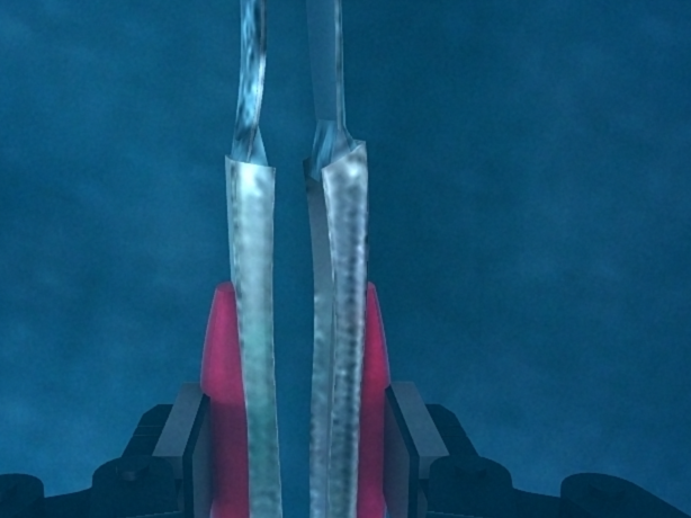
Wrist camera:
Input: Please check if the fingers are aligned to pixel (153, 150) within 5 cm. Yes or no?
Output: No.
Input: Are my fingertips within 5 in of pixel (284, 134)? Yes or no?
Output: Yes.
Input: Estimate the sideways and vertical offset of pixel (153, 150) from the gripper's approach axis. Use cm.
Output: 3.8 to the left, 5.6 up
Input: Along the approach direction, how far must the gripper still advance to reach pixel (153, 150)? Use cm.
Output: 5.5
